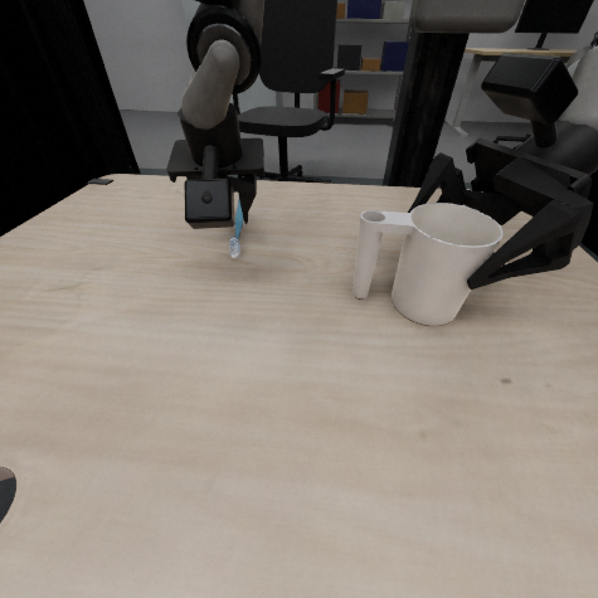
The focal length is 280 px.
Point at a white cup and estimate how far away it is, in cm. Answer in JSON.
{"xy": [432, 239], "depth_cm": 22.2}
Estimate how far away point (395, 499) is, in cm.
17.6
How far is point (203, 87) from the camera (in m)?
0.23
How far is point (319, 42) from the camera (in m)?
1.56
